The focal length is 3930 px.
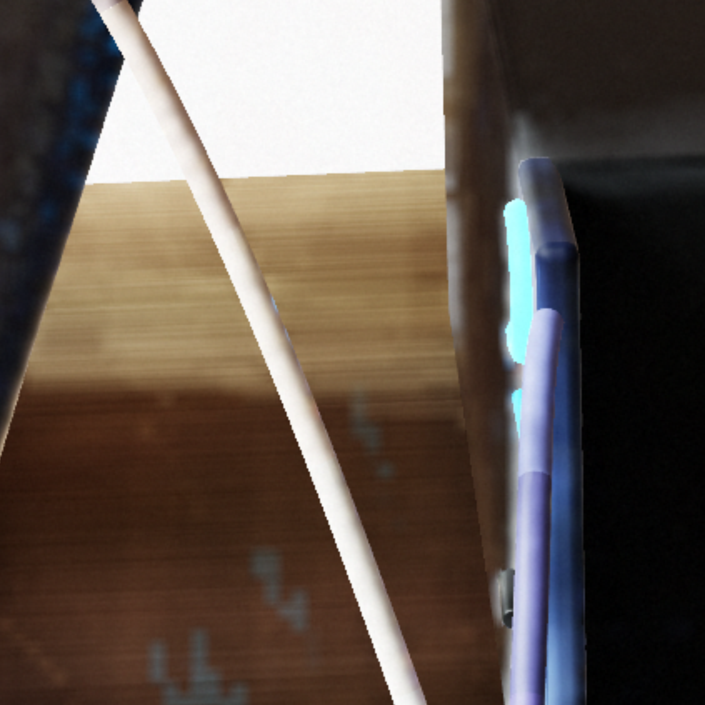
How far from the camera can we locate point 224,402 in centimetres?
99.3

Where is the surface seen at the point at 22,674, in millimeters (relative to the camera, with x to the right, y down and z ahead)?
(-71, 70, 853)

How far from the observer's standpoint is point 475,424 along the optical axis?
0.899 meters

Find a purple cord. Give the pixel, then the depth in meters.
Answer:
(534, 624), 0.579 meters

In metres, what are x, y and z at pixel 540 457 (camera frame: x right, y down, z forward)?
(0.028, 0.016, 0.596)

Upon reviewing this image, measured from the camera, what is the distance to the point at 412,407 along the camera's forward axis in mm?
986

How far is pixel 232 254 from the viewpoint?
57.8 cm

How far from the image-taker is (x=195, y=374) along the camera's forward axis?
1011 mm

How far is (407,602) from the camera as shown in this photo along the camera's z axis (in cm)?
88.0

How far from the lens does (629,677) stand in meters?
0.697

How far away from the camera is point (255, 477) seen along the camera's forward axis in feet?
3.110
